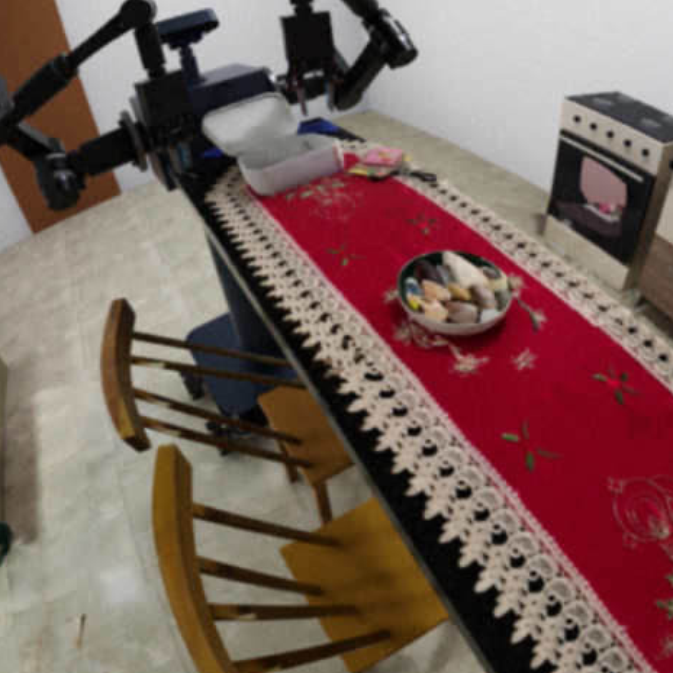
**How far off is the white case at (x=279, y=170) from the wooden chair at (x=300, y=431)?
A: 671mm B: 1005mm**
A

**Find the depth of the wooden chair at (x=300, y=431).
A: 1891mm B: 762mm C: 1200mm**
C

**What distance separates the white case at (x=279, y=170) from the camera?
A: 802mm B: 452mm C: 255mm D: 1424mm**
A

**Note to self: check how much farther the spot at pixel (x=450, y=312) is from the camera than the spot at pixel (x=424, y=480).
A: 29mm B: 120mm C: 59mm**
B

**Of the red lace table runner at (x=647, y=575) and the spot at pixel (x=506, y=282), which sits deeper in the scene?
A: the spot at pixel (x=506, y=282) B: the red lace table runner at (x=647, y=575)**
A

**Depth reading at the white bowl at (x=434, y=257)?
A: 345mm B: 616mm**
B

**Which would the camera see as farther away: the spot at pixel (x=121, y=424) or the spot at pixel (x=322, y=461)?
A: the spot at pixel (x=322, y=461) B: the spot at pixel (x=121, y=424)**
A

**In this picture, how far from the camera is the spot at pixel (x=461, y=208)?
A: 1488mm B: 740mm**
B

